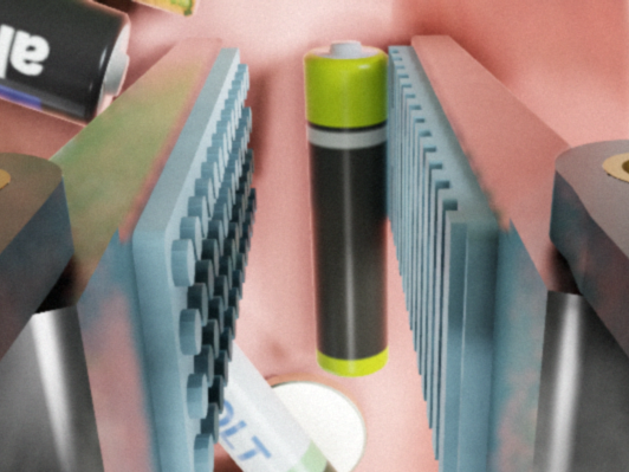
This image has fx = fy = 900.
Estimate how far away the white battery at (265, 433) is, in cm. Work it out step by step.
Physical size ≈ 1.0 cm
Edges: (234, 459), (291, 413)
Size in the image = sqrt((291 - 234)^2 + (459 - 413)^2) = 73 px
Depth = focal length * physical size / size in the image = 900 * 1.0 / 73 = 12.3 cm
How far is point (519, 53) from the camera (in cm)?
11.0
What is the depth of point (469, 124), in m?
0.075
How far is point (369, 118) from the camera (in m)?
0.108
